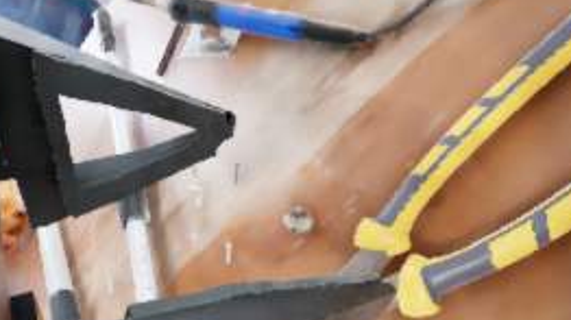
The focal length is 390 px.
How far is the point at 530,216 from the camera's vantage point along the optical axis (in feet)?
0.438

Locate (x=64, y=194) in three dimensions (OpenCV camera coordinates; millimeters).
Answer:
(-77, 14, 135)

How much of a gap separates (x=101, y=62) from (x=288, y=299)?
3.99 inches

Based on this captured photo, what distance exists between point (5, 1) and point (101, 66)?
2.511 feet

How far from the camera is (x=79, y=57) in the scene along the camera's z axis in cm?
12.3

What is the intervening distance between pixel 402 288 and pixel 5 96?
147 mm

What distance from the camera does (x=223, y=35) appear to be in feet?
1.084

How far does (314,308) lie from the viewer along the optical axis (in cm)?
6.7

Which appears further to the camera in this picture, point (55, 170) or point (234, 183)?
point (234, 183)

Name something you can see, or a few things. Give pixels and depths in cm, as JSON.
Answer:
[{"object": "blue soldering iron", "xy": [251, 20], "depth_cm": 26.9}]

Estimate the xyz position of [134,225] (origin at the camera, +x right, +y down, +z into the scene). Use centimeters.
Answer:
(-11.1, 5.0, 28.1)

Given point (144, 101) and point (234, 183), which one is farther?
point (234, 183)

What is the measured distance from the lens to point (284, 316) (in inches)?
2.39

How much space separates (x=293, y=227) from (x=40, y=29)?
2.501 feet

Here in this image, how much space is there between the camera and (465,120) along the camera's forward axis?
16.2cm

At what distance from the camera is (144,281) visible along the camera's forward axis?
0.251m

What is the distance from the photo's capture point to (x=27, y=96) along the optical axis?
0.118 m
